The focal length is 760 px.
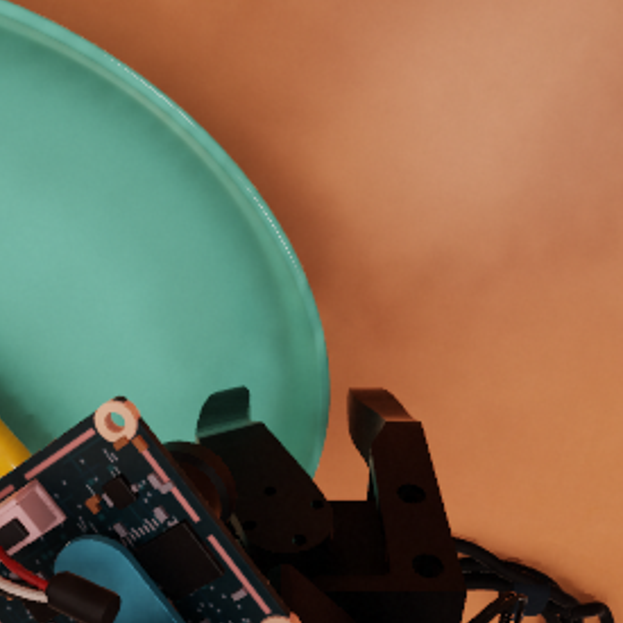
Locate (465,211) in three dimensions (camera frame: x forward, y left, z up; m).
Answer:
(0.199, -0.039, 0.026)

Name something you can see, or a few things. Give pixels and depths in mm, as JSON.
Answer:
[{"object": "coiled black cable", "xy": [569, 621], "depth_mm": 280}]

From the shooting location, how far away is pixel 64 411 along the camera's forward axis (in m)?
0.203

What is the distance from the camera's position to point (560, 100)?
0.184 m

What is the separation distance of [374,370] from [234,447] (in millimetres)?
95

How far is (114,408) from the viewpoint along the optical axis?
0.082m

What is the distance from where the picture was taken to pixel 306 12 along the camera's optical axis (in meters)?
0.174

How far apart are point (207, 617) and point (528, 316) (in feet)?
0.499

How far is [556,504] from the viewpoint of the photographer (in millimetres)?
255

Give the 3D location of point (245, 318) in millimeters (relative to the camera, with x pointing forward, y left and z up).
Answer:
(186, 16, -2)

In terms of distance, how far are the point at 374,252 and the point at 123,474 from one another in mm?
132

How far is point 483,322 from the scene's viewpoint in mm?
217

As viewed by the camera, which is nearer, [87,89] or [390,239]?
[87,89]

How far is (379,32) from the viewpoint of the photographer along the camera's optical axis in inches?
6.93

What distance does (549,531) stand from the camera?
262 mm

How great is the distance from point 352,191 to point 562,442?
109 millimetres
